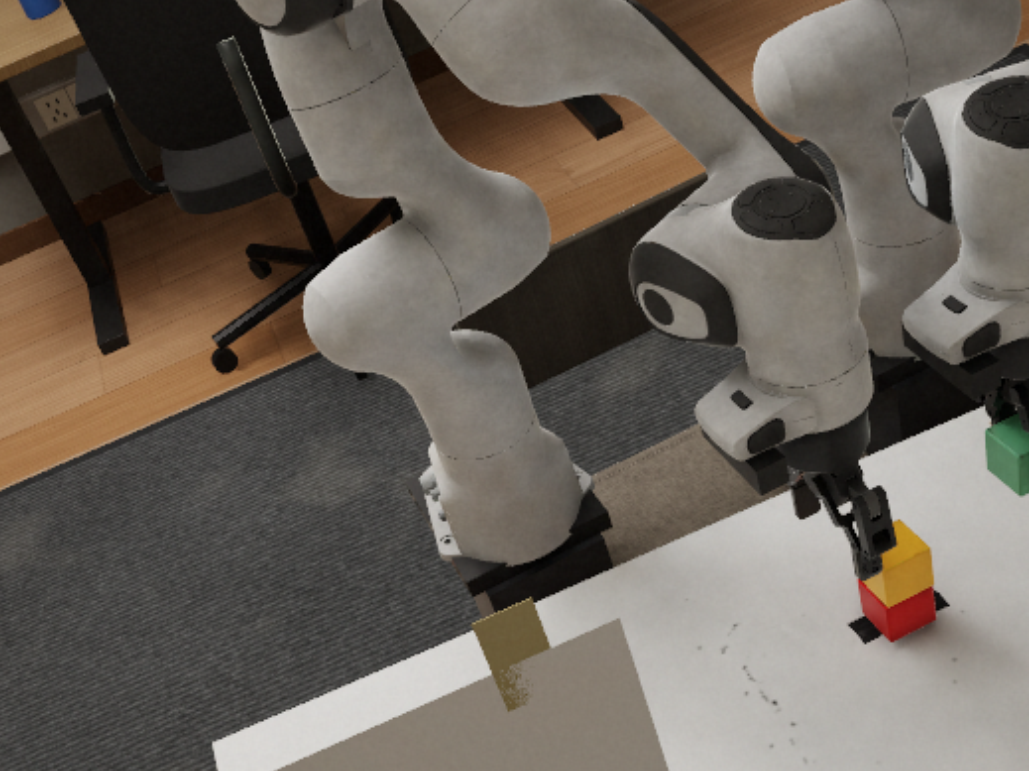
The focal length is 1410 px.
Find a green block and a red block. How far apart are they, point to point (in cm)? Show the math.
Green block: at (1014, 464), depth ≈ 118.3 cm
Red block: at (893, 631), depth ≈ 124.8 cm
Offset in the image plane ≈ 16.5 cm
Depth offset = 124.8 - 118.3 = 6.5 cm
Total distance = sqrt(offset in the image plane^2 + depth offset^2) = sqrt(16.5^2 + 6.5^2) = 17.7 cm
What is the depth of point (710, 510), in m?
1.710
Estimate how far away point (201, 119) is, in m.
2.656
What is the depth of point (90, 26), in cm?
247.6
